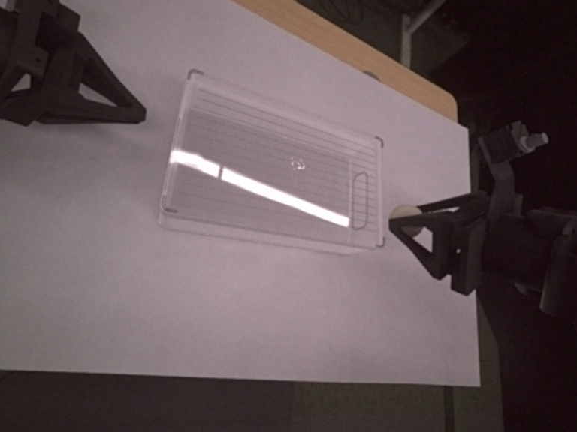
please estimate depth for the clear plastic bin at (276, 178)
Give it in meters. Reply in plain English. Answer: Estimated at 0.308m.
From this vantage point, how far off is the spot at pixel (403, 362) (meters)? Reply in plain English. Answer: Depth: 0.416m.
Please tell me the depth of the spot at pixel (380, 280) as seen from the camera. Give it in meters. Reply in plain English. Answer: Depth: 0.431m.
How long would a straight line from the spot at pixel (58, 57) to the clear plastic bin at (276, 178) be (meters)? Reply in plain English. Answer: Somewhere around 0.197m.
